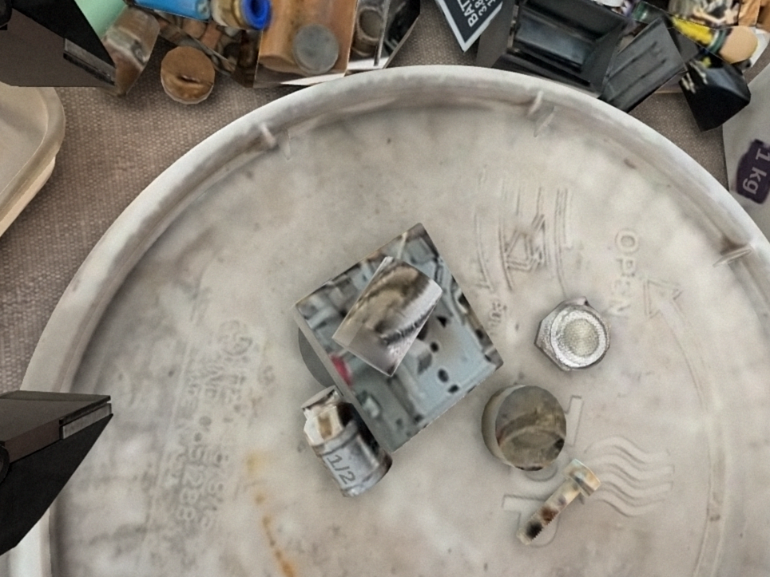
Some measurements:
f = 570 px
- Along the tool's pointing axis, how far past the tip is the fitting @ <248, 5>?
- 12.6 centimetres.
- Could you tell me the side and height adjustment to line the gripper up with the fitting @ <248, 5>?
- 0.8 centimetres right; 11.9 centimetres up.
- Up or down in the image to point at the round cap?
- Down.
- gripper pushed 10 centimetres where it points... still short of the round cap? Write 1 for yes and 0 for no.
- 1
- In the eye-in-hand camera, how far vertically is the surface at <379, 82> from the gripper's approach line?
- 8.8 centimetres up.
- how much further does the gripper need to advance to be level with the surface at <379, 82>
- 15.1 centimetres.
